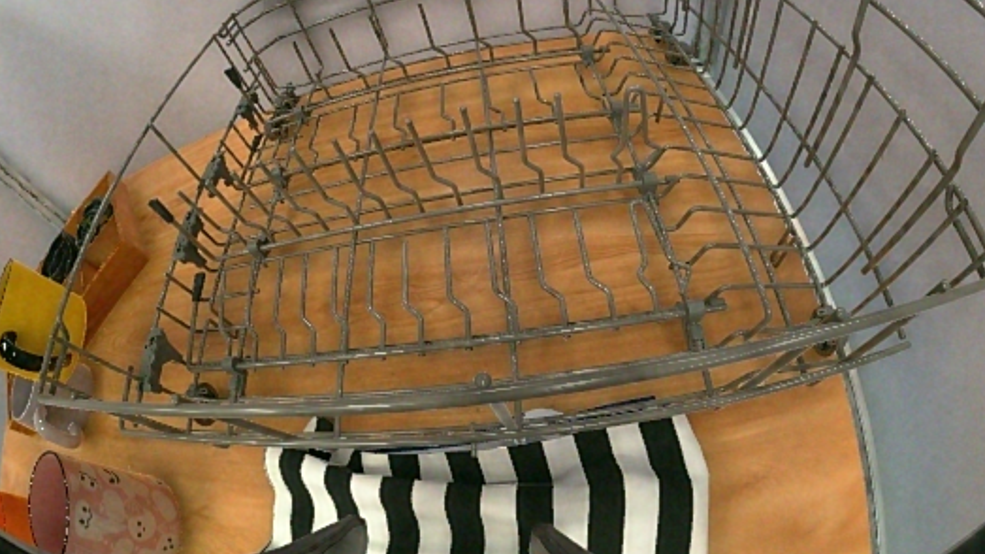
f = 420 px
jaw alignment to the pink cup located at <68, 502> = left 26 cm, down 9 cm
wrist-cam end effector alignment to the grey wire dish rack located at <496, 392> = right 1 cm, up 4 cm
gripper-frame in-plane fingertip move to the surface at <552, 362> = right 6 cm, down 5 cm
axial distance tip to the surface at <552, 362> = 16 cm
